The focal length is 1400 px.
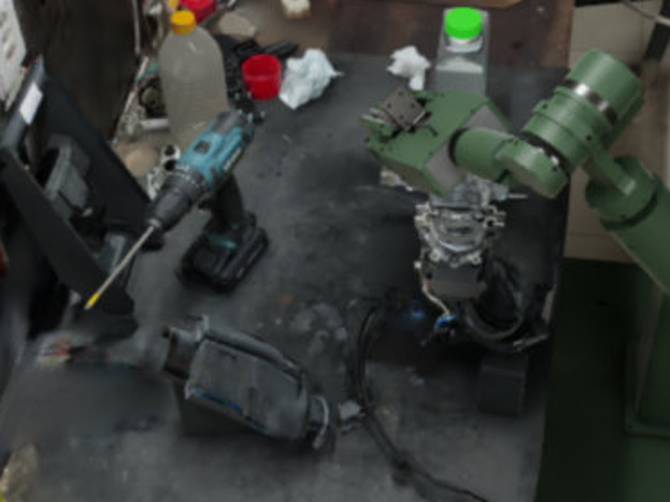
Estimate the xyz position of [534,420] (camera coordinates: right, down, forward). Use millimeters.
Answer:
(219, 187, 1567)

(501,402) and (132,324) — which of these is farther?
(132,324)

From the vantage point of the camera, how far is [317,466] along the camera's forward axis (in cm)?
153.4

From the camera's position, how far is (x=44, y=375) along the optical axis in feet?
5.336

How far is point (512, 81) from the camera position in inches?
76.02

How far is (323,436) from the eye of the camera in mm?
1506

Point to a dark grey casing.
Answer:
(222, 387)

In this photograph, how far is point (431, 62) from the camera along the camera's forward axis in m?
1.964

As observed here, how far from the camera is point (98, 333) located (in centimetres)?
166.5

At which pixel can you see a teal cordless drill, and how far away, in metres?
[220, 261], 1.684 metres

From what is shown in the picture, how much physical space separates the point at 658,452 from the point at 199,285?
2.846 ft

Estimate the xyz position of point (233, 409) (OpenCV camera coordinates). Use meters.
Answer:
(-0.107, 0.166, 1.460)

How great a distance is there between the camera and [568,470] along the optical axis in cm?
218.3

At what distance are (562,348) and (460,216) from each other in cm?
89.1

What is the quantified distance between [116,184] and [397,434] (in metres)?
0.455

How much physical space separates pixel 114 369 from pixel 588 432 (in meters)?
0.898

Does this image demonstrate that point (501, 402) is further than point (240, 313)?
No

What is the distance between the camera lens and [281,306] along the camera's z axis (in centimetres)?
168.3
